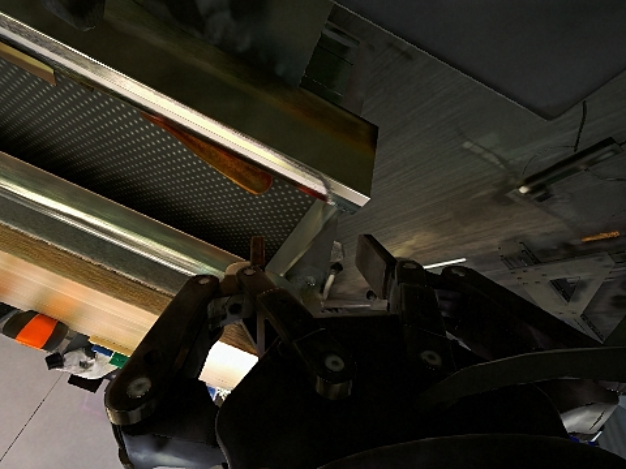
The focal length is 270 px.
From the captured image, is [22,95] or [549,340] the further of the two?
[22,95]

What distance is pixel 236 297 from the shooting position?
0.348ft

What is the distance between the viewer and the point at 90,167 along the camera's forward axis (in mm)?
261

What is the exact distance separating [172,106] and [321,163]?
0.081 meters

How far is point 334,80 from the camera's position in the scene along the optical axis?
490mm

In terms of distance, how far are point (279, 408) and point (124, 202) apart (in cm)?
33.9

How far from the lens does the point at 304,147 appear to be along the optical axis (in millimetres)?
147

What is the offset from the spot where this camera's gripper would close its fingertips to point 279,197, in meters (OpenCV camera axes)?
(-0.028, -0.043, 0.073)

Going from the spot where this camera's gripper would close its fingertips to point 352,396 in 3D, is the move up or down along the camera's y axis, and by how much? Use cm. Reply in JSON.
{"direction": "down", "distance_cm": 3.2}

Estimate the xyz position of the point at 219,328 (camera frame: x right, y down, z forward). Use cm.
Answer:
(-4.1, 4.0, 10.9)

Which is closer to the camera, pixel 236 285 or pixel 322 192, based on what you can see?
pixel 236 285

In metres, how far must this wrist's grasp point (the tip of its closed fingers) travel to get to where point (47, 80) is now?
0.246

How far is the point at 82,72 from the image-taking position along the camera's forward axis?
0.389ft

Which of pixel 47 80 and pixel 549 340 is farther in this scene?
pixel 47 80

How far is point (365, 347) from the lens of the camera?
0.085 metres

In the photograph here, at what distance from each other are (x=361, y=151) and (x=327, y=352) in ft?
0.421

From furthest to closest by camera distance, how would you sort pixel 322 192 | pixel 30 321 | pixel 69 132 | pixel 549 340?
1. pixel 30 321
2. pixel 69 132
3. pixel 322 192
4. pixel 549 340

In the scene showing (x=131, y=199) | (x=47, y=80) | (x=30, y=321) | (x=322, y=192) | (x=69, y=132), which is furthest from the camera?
(x=30, y=321)

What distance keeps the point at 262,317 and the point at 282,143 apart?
9.1 cm

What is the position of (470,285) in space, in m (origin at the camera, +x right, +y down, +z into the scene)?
(0.060, 0.020, 0.117)

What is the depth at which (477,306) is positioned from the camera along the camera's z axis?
115 millimetres

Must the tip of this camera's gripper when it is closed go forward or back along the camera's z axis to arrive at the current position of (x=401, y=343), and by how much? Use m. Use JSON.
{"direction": "back", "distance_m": 0.083}

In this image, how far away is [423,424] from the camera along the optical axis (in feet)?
0.215

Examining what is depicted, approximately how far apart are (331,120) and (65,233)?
223mm

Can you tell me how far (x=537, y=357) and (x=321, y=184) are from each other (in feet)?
0.372

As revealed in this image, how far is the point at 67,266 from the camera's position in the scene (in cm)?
18.1

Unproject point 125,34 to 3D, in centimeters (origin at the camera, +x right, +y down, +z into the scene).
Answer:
(-10.2, -10.8, 13.0)
